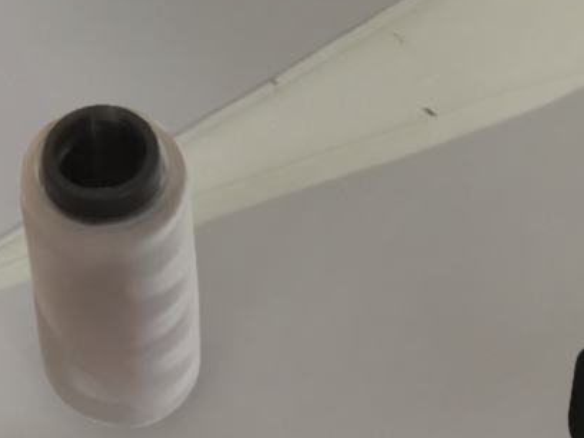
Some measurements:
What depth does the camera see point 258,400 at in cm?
33.8 cm.
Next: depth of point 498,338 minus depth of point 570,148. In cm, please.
-5.5 cm.
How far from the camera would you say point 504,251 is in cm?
38.5 cm.
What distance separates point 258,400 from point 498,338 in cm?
8.9 cm.
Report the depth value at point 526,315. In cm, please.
36.9 cm.
